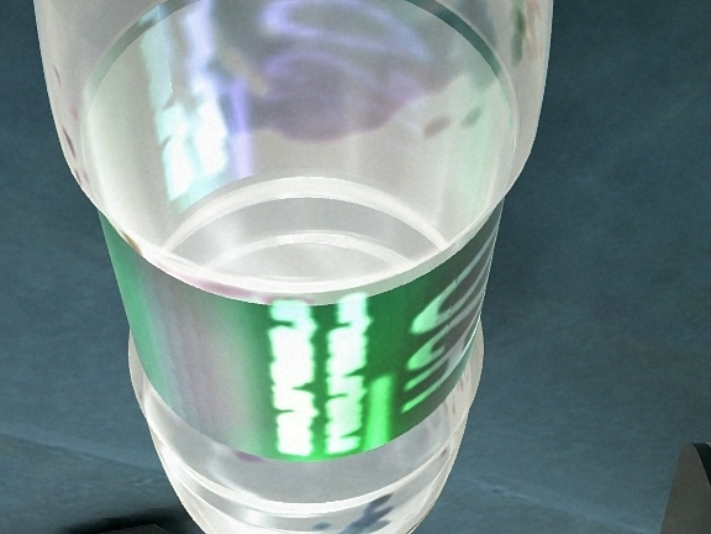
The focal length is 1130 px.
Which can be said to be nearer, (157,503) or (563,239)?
(563,239)

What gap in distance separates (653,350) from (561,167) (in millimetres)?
82

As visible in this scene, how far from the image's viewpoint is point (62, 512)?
14.77 inches

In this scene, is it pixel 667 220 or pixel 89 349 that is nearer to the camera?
pixel 667 220

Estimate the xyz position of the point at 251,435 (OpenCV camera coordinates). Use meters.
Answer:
(-0.017, 0.027, 0.183)

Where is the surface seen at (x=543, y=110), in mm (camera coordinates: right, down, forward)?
(36, -30, 216)

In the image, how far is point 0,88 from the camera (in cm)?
20.9

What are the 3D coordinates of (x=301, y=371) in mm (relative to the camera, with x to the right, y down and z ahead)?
(-8, 15, 164)

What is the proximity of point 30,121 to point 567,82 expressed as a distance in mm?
102

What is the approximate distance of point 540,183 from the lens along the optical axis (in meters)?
0.23

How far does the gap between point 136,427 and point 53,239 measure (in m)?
0.09

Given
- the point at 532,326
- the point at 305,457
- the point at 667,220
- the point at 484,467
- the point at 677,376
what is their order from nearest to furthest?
the point at 305,457 < the point at 667,220 < the point at 532,326 < the point at 677,376 < the point at 484,467

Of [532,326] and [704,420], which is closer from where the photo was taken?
[532,326]

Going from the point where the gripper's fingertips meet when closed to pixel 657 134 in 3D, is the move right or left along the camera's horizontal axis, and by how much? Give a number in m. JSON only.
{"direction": "right", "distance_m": 0.067}

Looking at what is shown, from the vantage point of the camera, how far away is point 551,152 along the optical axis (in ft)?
0.74

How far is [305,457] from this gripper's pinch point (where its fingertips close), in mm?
59

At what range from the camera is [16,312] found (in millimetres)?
273

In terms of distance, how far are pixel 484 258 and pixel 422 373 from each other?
0.86 inches

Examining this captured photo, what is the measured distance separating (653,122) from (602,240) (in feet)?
0.13

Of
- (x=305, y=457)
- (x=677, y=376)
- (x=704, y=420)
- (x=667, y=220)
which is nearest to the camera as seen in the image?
(x=305, y=457)

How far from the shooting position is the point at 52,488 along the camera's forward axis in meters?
0.36

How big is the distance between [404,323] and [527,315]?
0.12 meters

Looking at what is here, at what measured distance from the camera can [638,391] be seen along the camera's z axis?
1.018 ft

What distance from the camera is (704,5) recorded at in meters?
0.20

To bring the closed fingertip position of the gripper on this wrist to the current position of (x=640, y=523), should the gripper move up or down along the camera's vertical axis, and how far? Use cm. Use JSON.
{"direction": "down", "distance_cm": 6.5}

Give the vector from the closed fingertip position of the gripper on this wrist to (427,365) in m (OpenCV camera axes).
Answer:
(0.019, -0.007, 0.047)

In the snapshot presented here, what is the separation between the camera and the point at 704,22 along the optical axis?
199 mm
